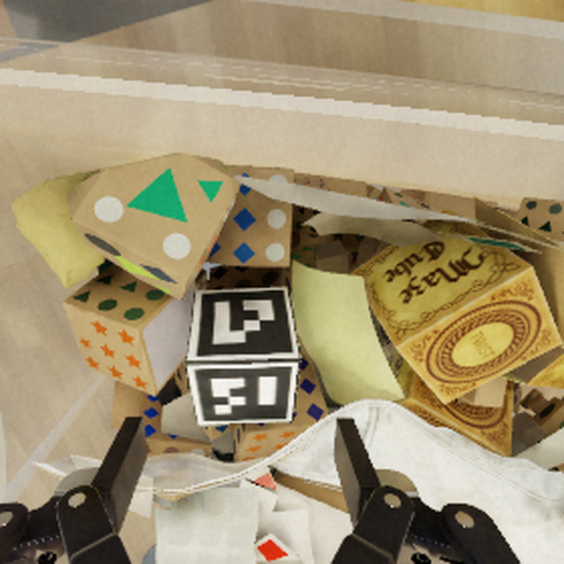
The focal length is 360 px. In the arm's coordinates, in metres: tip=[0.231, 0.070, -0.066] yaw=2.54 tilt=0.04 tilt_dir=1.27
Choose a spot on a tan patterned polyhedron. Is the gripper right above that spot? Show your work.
Tan patterned polyhedron: pixel (129, 218)
Where the gripper would land: (242, 388)
Error right in the picture: about -0.048 m
Error up in the picture: about 0.088 m
Picture right, in the arm's axes = (cos(yaw), sin(yaw)) = (cos(2.54), sin(2.54)) = (-0.824, 0.566)
Picture up, in the arm's axes = (-sin(yaw), cos(yaw)) = (-0.566, -0.824)
Move = error right * picture right + error up * picture up = -0.048 * (-0.824, 0.566) + 0.088 * (-0.566, -0.824) = (-0.010, -0.100) m
Goal = tip + move = (0.231, 0.070) + (-0.010, -0.100) = (0.221, -0.030) m
Length of the move = sqrt((-0.010)^2 + (-0.100)^2) = 0.100 m
Lined up (within 0.02 m)? 0.100 >= 0.02, so no
